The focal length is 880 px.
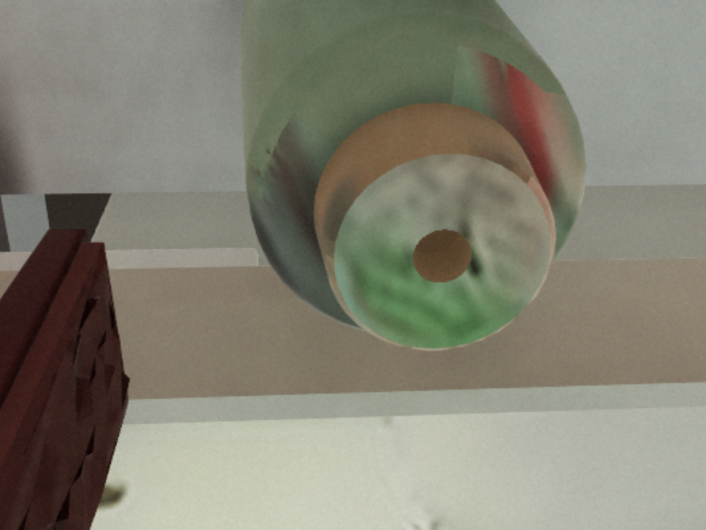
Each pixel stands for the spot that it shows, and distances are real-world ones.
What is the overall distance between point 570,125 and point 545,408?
0.05 meters

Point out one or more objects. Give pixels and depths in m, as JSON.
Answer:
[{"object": "green thread spool", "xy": [456, 131], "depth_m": 0.104}]

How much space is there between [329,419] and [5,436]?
0.08m

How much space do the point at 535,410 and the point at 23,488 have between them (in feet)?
0.32

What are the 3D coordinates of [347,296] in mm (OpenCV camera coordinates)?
(-1, 4, 108)

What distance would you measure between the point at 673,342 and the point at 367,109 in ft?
0.30

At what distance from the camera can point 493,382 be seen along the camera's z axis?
0.516ft

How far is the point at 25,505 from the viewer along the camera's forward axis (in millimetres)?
64

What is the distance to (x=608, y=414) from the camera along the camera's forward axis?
144 mm

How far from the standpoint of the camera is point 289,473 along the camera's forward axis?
0.14m

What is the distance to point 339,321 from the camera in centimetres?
13.1

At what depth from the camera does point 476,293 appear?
110mm

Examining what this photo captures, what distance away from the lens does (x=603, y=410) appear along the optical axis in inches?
5.66

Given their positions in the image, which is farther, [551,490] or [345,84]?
[551,490]

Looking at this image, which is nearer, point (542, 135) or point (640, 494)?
point (542, 135)

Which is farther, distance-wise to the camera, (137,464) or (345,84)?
(137,464)

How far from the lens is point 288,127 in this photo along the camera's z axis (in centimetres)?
11.5

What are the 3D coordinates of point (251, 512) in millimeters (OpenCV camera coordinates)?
(-17, 42, 148)
